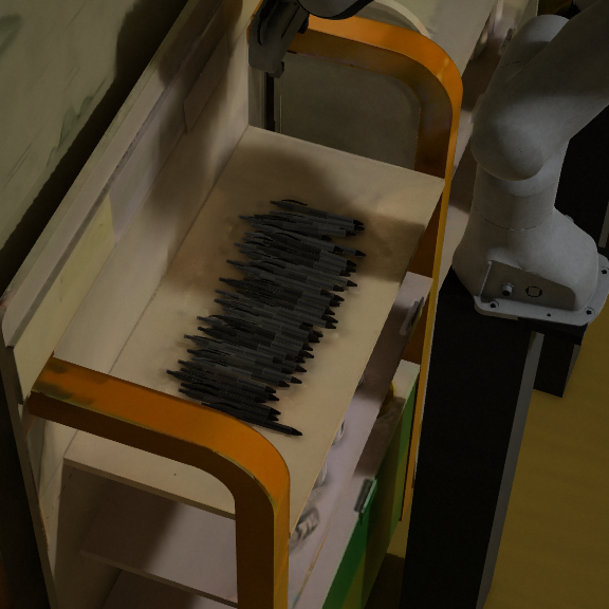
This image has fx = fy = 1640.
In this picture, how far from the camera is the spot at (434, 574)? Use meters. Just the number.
2.90

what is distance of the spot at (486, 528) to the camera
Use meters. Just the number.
2.72

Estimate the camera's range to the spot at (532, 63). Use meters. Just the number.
1.99

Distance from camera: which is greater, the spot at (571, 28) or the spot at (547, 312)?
spot at (547, 312)

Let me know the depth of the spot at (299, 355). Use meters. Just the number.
2.23

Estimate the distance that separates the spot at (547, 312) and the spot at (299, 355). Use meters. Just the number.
0.35

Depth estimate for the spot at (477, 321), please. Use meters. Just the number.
2.34

